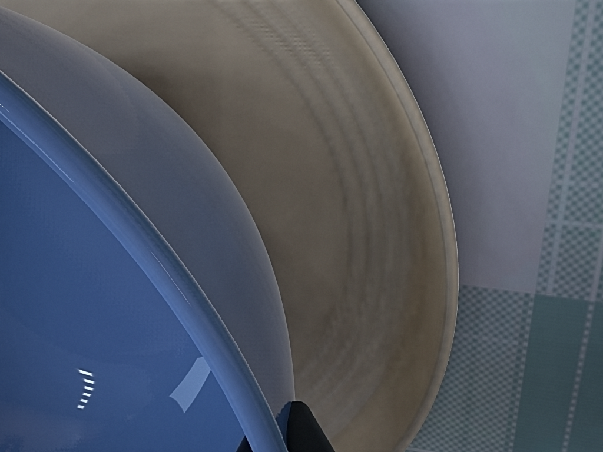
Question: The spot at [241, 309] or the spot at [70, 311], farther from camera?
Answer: spot at [70, 311]

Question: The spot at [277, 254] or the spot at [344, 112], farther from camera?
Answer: spot at [277, 254]

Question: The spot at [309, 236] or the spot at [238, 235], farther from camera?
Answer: spot at [309, 236]

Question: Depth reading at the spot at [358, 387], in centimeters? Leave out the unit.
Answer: 18.6

